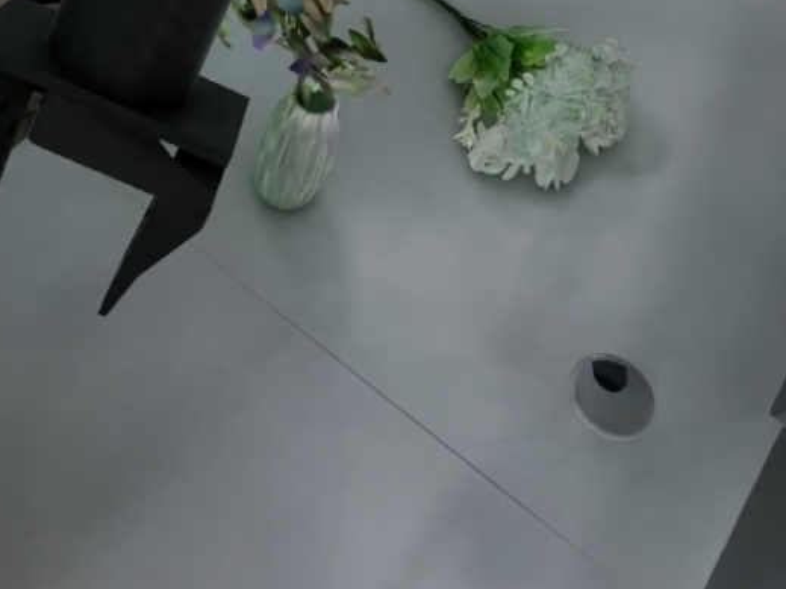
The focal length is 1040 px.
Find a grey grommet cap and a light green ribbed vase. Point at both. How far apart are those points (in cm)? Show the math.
Grey grommet cap: pixel (627, 412), depth ~ 80.3 cm
Light green ribbed vase: pixel (283, 183), depth ~ 80.3 cm
Difference across the image ~ 31.9 cm
Depth difference = 80.3 - 80.3 = 0.0 cm
Distance = sqrt(difference across the image**2 + depth difference**2) = sqrt(31.9**2 + 0.0**2) = 31.9 cm
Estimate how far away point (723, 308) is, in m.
0.88
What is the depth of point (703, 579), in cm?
74.6
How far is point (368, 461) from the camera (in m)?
0.74
